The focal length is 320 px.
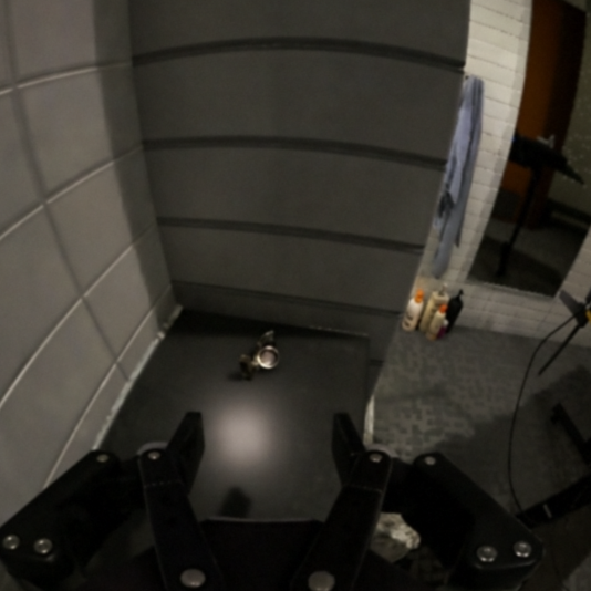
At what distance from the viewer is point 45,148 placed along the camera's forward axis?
0.131 m

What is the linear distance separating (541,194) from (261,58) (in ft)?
4.863

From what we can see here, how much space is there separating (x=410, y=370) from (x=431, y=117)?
1.387 m

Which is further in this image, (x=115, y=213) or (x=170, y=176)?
(x=170, y=176)

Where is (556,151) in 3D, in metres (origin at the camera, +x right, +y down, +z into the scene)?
(1.120, -0.627, 0.947)

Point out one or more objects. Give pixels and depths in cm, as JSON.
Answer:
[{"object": "white bottle", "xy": [415, 308], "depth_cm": 151.0}, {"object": "cream bottle", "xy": [443, 299], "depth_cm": 144.8}]

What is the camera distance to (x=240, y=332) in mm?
319

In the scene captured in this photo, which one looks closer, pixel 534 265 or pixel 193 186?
pixel 193 186

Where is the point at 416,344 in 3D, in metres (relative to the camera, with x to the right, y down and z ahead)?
(0.620, 0.245, 1.534)

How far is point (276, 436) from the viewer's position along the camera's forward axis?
0.769ft

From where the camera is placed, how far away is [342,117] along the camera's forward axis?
196 millimetres

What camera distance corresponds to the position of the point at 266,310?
32.3cm

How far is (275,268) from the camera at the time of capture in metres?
0.288

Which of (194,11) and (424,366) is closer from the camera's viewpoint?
(194,11)

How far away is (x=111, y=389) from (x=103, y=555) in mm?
140

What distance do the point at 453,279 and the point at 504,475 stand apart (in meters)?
0.959

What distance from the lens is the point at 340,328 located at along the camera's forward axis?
1.055 feet

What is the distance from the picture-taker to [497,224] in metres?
1.238
